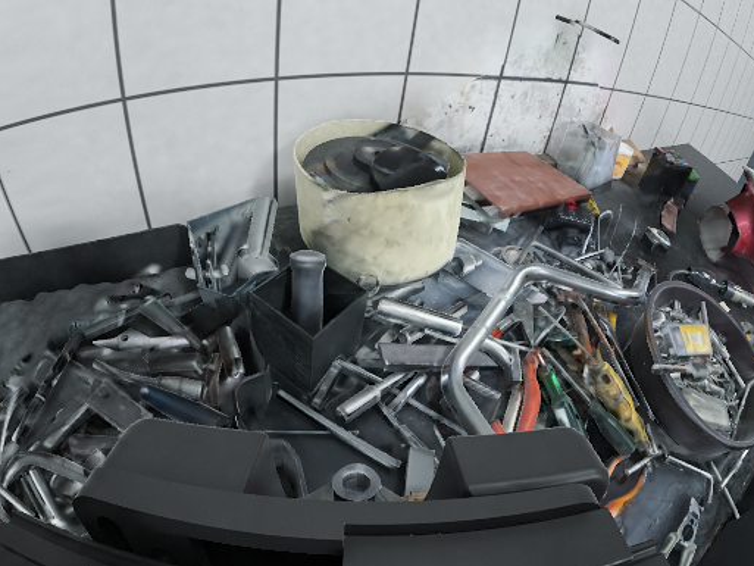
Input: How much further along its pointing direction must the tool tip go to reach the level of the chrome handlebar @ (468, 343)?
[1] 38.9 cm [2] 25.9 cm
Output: [2] 25.9 cm
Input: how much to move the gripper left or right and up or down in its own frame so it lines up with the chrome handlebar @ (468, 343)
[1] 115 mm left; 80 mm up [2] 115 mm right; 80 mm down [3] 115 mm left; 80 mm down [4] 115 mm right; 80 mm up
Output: [2] 115 mm right; 80 mm down
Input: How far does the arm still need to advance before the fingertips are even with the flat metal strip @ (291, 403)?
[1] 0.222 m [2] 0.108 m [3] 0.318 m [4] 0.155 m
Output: [1] 0.222 m
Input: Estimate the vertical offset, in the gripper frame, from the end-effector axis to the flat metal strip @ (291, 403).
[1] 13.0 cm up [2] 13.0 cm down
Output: [2] 13.0 cm down
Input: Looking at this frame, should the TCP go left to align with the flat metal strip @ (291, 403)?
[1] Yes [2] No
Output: [1] Yes
